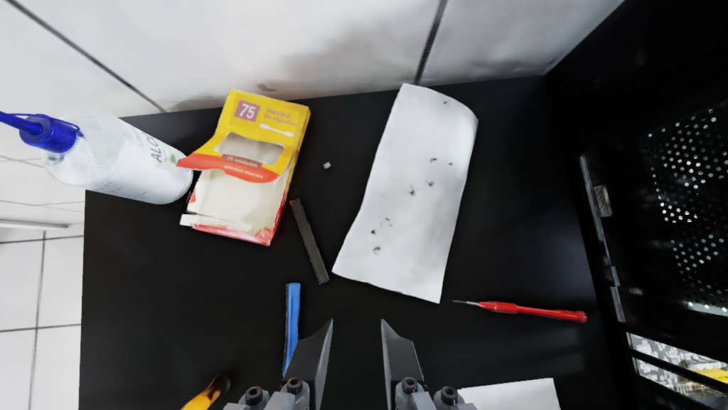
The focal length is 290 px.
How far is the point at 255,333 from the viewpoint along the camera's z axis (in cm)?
27.7

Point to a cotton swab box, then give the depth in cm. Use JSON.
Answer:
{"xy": [264, 127], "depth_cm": 29.2}

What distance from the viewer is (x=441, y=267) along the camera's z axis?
282 millimetres

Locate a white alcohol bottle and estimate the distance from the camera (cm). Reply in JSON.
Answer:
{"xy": [103, 154], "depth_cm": 20.5}

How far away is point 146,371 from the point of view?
0.891 feet

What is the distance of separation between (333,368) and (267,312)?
82 millimetres

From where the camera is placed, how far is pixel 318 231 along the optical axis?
29.2 centimetres

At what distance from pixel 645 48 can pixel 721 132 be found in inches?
3.19

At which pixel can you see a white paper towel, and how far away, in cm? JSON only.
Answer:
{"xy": [427, 192], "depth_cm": 27.4}

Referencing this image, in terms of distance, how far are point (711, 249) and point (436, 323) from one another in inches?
7.77

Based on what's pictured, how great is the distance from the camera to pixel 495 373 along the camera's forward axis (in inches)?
10.69

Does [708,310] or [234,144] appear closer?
[708,310]

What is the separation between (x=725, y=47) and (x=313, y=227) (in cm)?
31.0

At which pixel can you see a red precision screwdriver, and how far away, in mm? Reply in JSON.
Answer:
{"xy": [500, 306], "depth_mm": 272}

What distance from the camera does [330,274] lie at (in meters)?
0.286

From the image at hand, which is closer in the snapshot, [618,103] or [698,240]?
[698,240]

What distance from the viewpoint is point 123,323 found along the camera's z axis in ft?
0.912

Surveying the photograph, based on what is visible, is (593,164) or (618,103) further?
(593,164)

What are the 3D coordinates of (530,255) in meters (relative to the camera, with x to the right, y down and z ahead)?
(0.167, 0.051, 0.289)

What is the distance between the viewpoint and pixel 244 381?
27.0cm

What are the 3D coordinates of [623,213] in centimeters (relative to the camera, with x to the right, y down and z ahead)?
(21.8, 0.7, 24.2)
